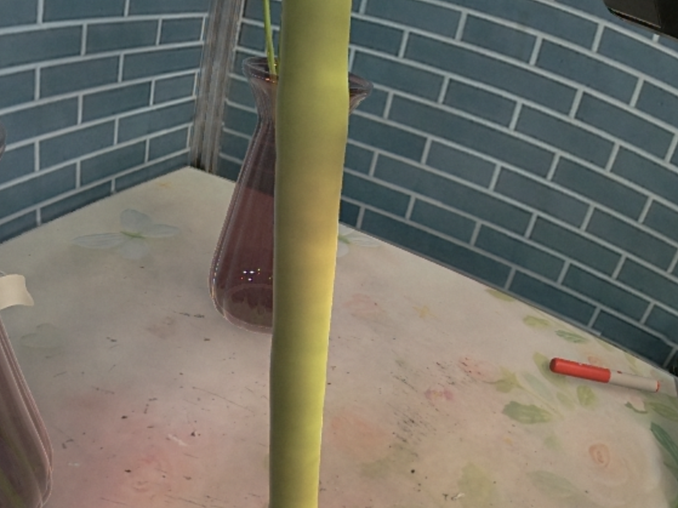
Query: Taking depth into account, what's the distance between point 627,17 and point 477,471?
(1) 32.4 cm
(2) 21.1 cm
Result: (1) 32.4 cm
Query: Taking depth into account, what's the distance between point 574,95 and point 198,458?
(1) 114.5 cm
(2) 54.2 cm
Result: (2) 54.2 cm
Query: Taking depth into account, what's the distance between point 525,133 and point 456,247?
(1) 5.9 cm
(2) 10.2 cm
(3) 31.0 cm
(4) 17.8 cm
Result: (4) 17.8 cm
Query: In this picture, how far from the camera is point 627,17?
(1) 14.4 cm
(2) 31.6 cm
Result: (1) 14.4 cm
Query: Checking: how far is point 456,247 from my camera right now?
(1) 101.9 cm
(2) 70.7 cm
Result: (2) 70.7 cm
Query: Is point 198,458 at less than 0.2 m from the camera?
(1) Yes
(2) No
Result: (2) No
